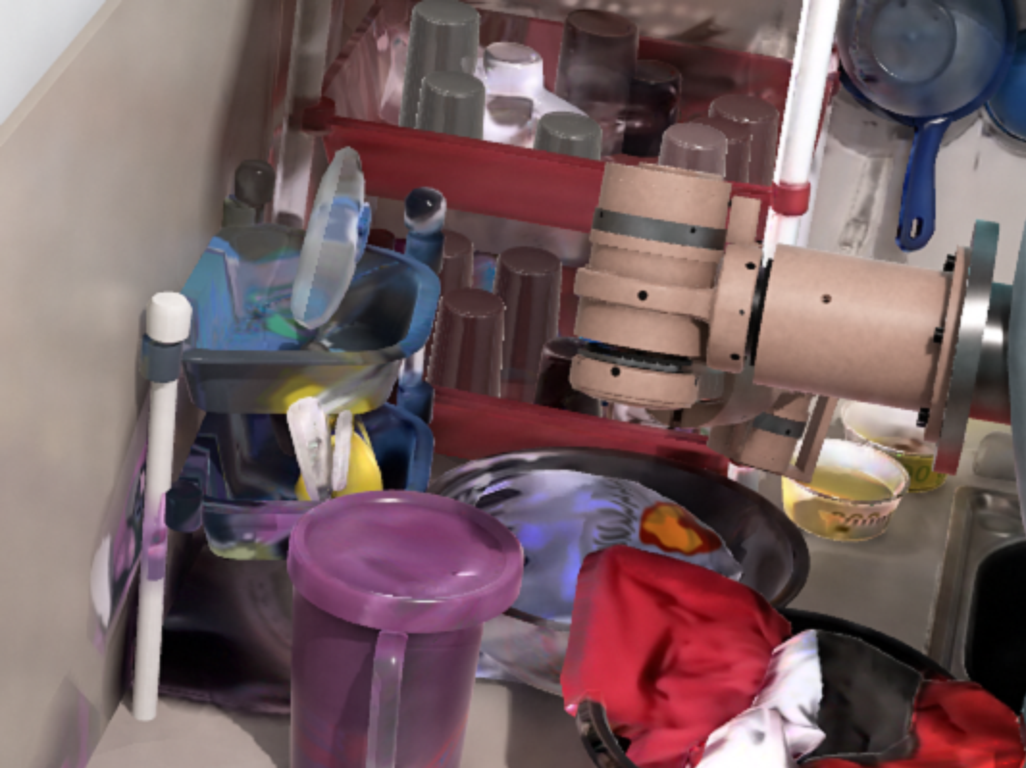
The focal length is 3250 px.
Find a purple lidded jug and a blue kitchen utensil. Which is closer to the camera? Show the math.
Purple lidded jug: at (337, 541), depth: about 229.8 cm
Blue kitchen utensil: at (921, 68), depth: about 269.1 cm
Depths: 229.8 < 269.1
Answer: purple lidded jug
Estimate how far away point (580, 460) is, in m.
2.677
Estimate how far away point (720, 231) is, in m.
2.106
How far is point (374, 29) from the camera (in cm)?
276.9
